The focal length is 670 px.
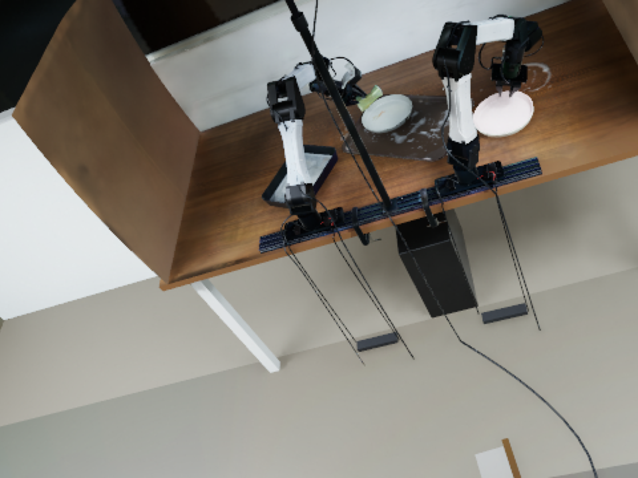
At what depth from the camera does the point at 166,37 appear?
254.8 centimetres

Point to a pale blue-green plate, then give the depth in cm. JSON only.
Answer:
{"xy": [400, 110], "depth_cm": 236.2}

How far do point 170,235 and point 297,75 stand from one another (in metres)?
0.74

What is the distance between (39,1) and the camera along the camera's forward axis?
2.44m

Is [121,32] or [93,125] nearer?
[93,125]

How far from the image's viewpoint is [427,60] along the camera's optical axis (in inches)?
98.49

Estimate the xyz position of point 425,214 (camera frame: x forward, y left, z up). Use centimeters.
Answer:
(201.0, -31.9, 7.3)

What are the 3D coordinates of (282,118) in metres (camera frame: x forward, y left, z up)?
(2.042, 0.111, 0.364)

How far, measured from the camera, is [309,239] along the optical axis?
2136 millimetres

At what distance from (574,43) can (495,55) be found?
0.27 metres

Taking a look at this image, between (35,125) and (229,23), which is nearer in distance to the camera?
(35,125)

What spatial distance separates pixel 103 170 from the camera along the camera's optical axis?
211.7cm

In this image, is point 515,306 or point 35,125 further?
point 515,306

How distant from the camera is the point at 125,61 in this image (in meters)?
2.41

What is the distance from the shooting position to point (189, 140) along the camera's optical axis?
8.929 feet

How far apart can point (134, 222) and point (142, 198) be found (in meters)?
0.12

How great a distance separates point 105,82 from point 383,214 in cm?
102.9

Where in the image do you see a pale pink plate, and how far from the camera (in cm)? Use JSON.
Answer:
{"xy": [488, 116], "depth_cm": 215.3}

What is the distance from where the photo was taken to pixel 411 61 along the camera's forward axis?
2538mm
